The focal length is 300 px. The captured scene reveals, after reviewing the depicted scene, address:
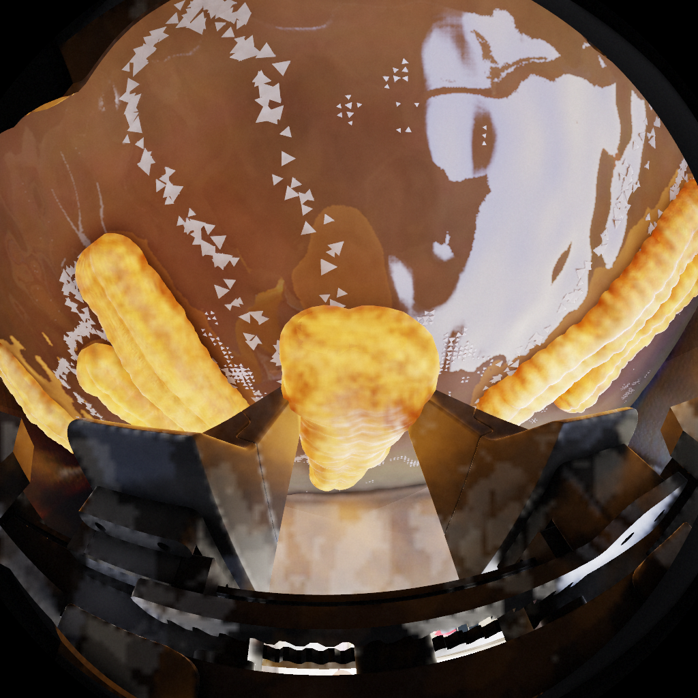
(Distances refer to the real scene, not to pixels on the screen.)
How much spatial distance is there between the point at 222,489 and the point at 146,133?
4.34 inches

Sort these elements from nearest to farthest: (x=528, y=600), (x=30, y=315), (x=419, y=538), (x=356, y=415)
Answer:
(x=528, y=600) → (x=356, y=415) → (x=30, y=315) → (x=419, y=538)

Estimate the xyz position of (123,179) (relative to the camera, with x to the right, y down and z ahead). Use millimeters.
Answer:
(-83, -63, 74)

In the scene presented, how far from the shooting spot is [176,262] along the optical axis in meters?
0.10

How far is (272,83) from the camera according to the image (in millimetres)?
62

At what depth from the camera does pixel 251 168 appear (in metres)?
0.08

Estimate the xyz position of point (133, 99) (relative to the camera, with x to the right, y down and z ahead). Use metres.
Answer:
(-0.072, -0.083, 0.054)

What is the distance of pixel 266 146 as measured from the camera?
0.251 feet

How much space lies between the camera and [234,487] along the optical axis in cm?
4.5

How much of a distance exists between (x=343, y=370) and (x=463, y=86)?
96 mm

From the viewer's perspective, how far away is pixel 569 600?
2.6cm

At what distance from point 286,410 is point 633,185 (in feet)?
0.58

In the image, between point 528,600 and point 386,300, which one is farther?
point 386,300

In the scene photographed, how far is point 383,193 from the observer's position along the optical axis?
90 millimetres

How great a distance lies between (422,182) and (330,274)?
0.05m

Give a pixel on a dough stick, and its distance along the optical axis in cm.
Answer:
(157, 326), 10.5 cm

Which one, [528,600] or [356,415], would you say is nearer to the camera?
[528,600]

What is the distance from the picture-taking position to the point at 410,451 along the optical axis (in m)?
0.22
